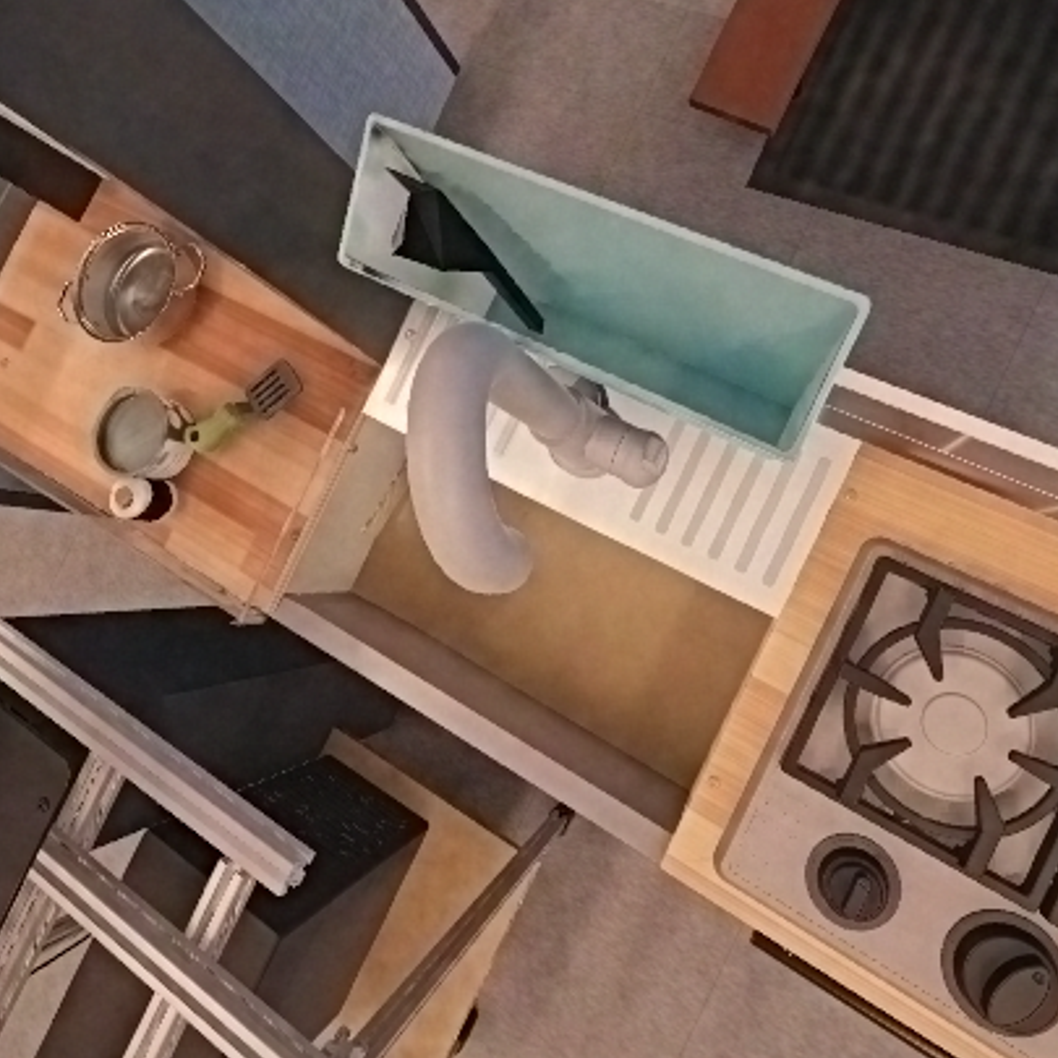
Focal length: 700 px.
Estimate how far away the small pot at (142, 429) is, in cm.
53.4
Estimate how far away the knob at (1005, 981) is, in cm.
34.2
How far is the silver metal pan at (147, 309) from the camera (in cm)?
53.3
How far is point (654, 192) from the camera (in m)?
1.034
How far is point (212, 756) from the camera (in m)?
0.662
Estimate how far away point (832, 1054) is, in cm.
83.0
